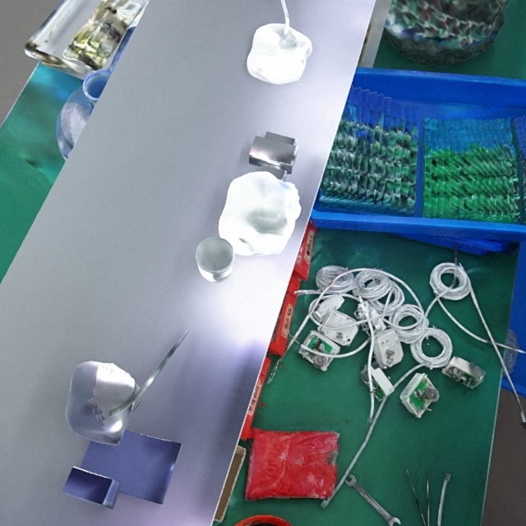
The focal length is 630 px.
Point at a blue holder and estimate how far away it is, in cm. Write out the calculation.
Position in the image: (145, 474)
Endpoints: (84, 456), (170, 484)
Span in pixels = √((170 - 84)² + (484 - 456)²) = 90 px
Real span ≈ 10.1 cm
Depth = focal length × real span / span in pixels = 630 × 10.1 / 90 = 70.7 cm
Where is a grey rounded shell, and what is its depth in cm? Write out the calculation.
Position in the image: (85, 397)
Endpoints: (97, 442), (111, 363)
Span in pixels = √((111 - 97)² + (442 - 363)²) = 80 px
Real span ≈ 8.6 cm
Depth = focal length × real span / span in pixels = 630 × 8.6 / 80 = 67.7 cm
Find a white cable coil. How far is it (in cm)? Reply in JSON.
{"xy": [459, 290], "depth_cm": 129.8}
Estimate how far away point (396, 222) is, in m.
1.211
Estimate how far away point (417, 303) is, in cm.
128.7
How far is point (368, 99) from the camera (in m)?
1.350
